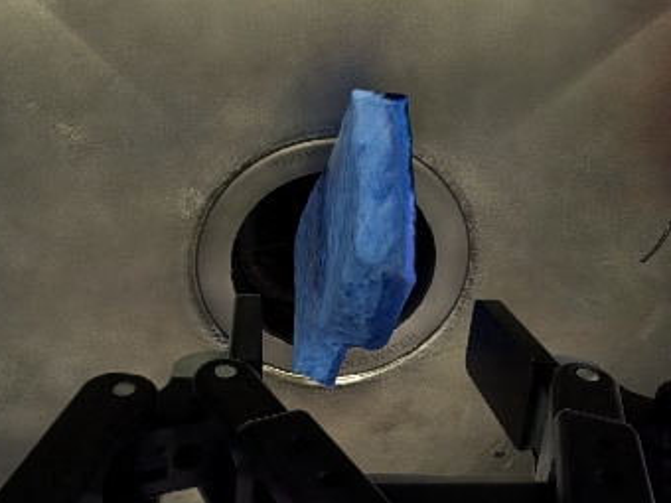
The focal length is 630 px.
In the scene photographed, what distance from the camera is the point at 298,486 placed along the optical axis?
0.085 meters

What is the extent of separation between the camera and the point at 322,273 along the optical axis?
0.702 feet

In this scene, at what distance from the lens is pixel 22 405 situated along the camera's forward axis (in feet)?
0.919

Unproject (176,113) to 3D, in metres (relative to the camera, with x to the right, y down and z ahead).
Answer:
(-0.059, -0.051, 0.229)

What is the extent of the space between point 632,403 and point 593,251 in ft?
0.504

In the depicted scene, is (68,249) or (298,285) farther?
(298,285)

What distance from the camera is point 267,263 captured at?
0.986 ft

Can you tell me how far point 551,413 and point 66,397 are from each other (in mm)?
233

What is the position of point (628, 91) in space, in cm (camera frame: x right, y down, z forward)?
(10.8, -6.0, 24.2)

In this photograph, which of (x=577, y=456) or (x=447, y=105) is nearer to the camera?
(x=577, y=456)

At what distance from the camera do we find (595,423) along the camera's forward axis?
0.106m

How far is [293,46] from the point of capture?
22.2 centimetres

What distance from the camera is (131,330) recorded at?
0.271 m

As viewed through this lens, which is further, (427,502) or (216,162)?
(216,162)

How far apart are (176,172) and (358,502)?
0.595 ft

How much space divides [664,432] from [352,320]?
0.086 m

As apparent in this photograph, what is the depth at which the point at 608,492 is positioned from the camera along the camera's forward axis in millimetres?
91
